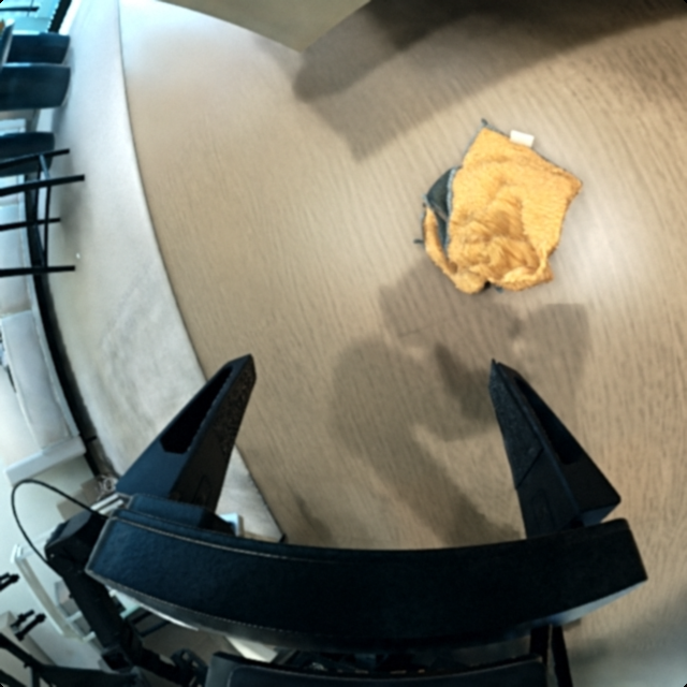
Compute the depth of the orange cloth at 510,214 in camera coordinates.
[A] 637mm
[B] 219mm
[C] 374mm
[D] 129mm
[B]
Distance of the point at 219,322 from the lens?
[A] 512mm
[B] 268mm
[A]
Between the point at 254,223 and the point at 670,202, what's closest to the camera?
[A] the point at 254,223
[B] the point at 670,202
[B]
